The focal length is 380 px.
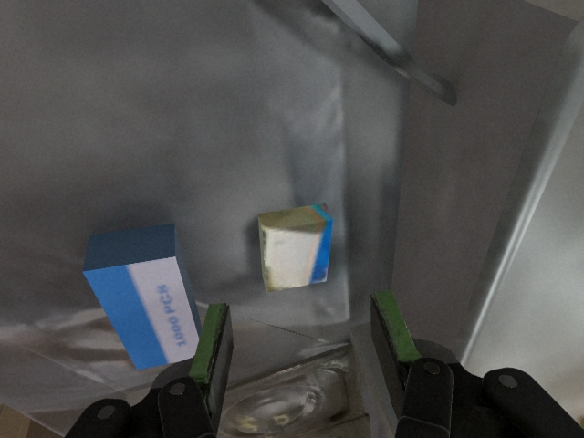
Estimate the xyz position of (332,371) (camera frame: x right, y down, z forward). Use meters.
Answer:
(0.035, 0.133, 0.331)

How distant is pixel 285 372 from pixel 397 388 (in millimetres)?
200

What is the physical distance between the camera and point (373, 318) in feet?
0.484

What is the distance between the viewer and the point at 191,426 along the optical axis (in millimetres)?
98

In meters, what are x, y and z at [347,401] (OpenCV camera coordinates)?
(0.056, 0.183, 0.382)

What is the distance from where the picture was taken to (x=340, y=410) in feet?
1.291

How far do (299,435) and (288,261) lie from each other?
285mm

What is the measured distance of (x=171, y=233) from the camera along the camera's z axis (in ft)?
0.570

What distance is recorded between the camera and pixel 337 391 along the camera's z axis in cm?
36.1

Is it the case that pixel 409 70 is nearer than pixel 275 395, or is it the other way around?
pixel 409 70

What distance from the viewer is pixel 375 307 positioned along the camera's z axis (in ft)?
0.465

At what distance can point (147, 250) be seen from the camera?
16.6 centimetres

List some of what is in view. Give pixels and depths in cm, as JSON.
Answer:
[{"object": "small white block", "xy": [287, 262], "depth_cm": 19.7}]

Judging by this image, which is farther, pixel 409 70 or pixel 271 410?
pixel 271 410

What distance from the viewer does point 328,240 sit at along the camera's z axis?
193 mm

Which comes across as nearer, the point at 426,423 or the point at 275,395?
the point at 426,423

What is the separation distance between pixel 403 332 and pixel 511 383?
0.034 meters
